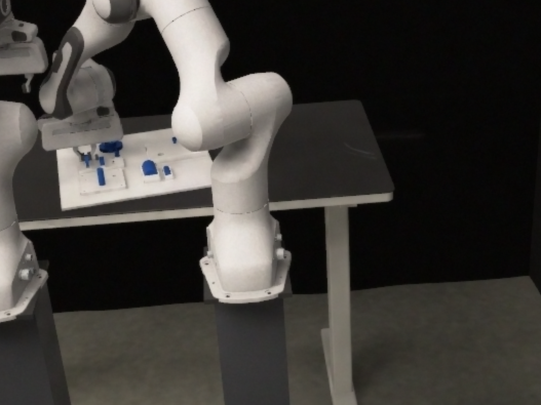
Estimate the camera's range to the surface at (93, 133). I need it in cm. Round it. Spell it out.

two hundred twenty-nine centimetres

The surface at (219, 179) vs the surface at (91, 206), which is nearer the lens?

the surface at (219, 179)

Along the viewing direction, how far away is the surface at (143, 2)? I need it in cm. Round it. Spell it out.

one hundred seventy-eight centimetres

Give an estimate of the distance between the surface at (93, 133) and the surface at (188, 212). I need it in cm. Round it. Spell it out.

thirty-four centimetres

